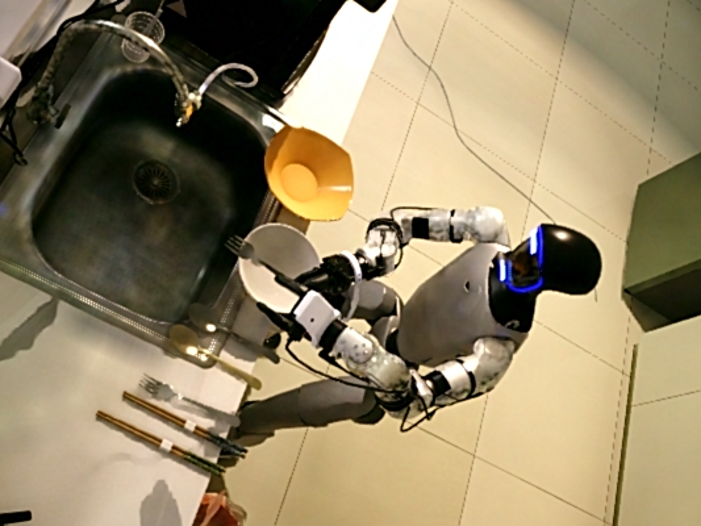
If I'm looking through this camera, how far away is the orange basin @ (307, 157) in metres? 1.58
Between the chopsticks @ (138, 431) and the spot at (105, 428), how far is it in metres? 0.05
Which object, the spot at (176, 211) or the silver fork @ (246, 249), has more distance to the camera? spot at (176, 211)
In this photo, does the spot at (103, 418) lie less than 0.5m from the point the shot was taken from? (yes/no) No
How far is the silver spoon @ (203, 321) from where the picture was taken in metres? 1.38
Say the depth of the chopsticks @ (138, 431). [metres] 1.26
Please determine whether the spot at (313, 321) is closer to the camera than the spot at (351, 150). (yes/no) Yes
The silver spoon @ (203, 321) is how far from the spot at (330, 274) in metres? 0.25
